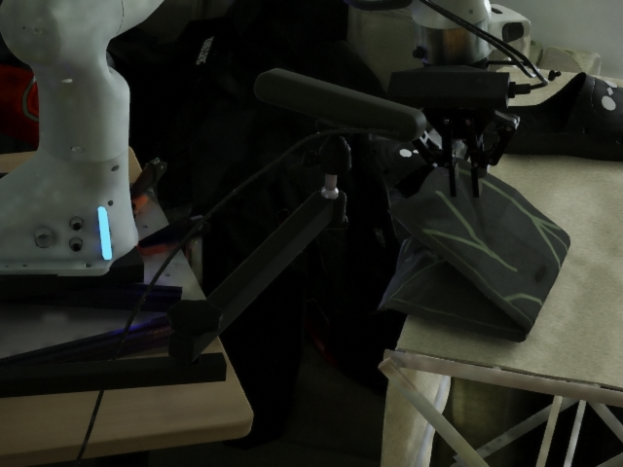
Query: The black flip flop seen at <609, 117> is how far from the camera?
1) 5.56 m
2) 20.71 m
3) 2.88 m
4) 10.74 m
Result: 3
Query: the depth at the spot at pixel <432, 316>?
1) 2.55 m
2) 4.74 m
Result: 1
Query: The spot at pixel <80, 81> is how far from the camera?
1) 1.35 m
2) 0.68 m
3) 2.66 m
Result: 3
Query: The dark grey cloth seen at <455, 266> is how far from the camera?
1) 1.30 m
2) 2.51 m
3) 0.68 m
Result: 2
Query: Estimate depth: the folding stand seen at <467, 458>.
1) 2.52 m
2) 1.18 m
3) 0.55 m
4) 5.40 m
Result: 1
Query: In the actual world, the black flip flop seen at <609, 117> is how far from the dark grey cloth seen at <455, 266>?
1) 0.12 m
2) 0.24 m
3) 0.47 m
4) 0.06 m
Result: 3
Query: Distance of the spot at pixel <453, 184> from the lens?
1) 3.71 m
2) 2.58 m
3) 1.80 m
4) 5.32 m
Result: 2
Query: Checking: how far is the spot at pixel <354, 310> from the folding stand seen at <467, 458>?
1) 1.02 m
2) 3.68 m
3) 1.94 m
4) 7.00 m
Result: 1
